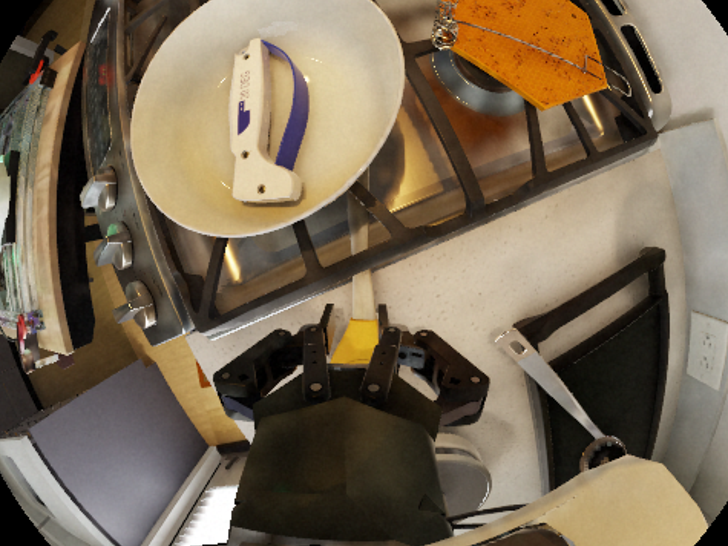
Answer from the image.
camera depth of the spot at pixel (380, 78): 17.1 centimetres
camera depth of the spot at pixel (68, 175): 32.8 centimetres
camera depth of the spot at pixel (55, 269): 30.7 centimetres
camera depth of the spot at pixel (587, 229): 24.0 centimetres
